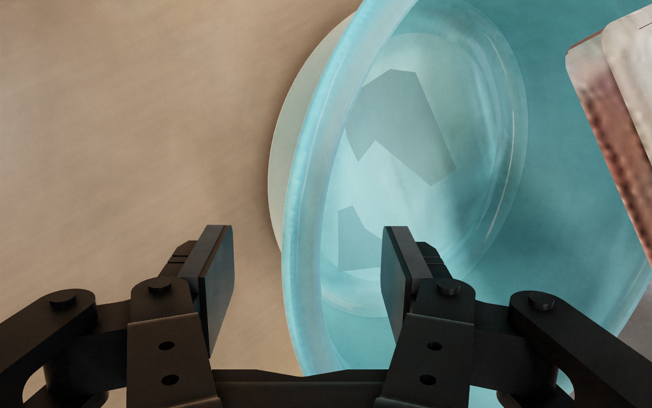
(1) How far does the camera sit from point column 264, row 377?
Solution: ~8.8 centimeters
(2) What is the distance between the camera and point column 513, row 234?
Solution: ~32.1 centimeters
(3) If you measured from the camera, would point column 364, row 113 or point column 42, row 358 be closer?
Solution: Point column 42, row 358
